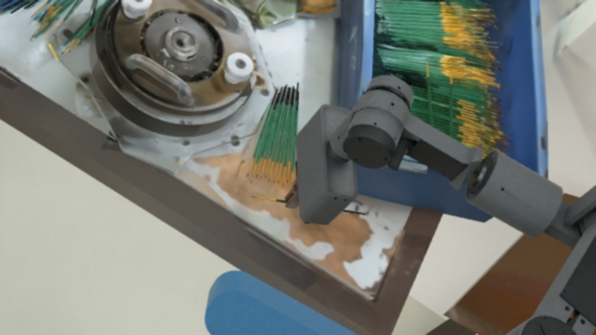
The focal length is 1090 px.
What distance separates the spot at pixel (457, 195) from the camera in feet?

5.4

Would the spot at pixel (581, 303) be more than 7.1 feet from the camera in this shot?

No

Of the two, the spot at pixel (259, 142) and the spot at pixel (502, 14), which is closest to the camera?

spot at pixel (259, 142)

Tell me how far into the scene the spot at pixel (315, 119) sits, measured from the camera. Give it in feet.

4.8

